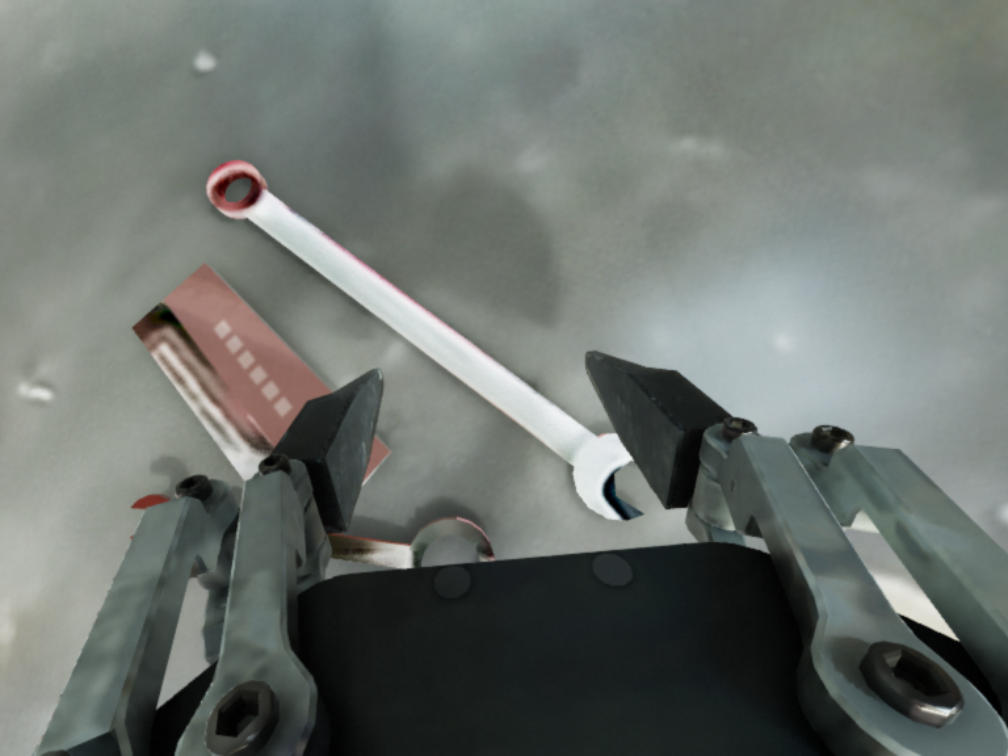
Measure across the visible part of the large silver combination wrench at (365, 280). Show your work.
Real size ≈ 20.7 cm
Edges: (221, 164), (614, 479)
Apparent size = sqrt((614 - 221)^2 + (479 - 164)^2) = 504 px
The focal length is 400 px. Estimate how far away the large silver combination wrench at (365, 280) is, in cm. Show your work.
Distance = focal length * real size / apparent size = 400 * 20.7 / 504 = 16.4 cm
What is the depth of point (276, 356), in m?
0.157
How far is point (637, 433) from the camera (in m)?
0.097
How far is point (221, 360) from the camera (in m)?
0.158
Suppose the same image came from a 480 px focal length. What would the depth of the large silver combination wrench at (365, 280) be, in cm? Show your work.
Distance = focal length * real size / apparent size = 480 * 20.7 / 504 = 19.7 cm
